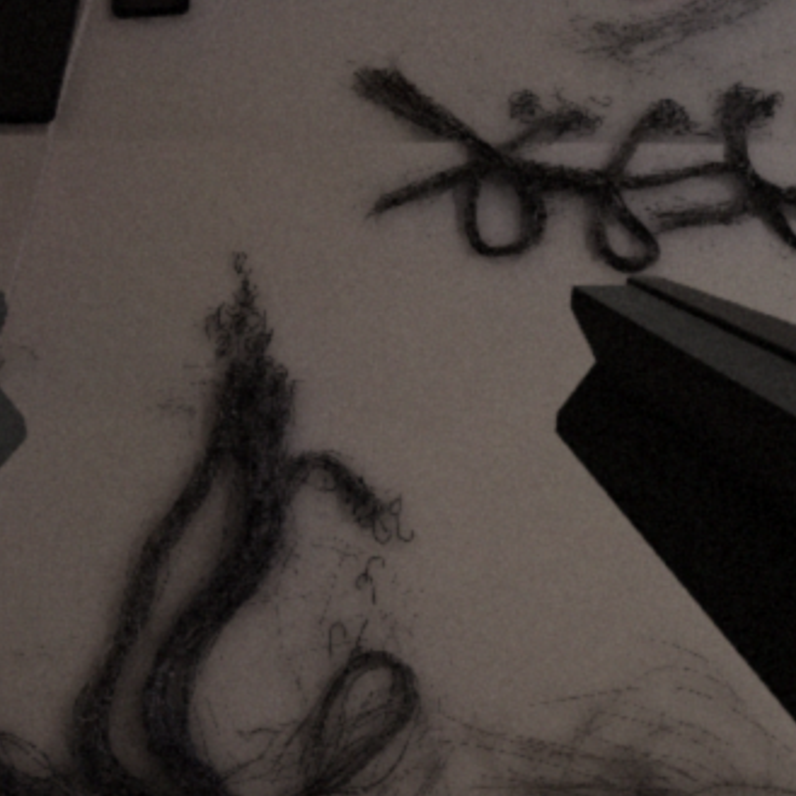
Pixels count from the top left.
Operator: pointing at pixel (414, 693): required horizontal and vertical move
Robot: right by 6.3 cm and down by 26.4 cm
Operator: Looking at this frame, should the TCP go left to align with pixel (156, 277)?
Robot: yes
Operator: What's the spacing between the jaw tips and pixel (398, 434)?
Robot: approximately 36.4 cm
Operator: Advance the TCP 70 cm along its approach direction: would it remain short of pixel (156, 277)?
Robot: no
Operator: After a 10 cm push forward along its pointing axis, is the end effector still shy of pixel (414, 693)?
Robot: yes
